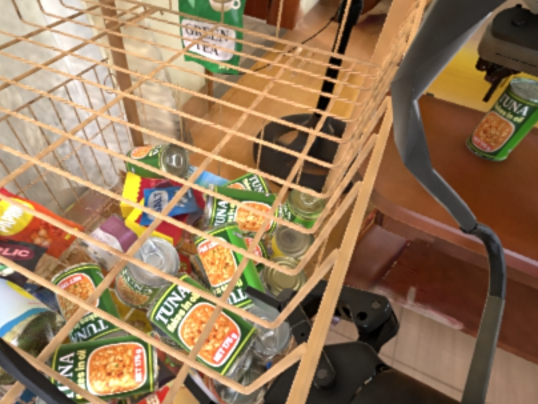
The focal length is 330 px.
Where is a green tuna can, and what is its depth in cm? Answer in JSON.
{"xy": [493, 136], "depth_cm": 42.1}
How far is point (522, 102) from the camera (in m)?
0.382
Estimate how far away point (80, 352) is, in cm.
28.2
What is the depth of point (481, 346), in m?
0.136
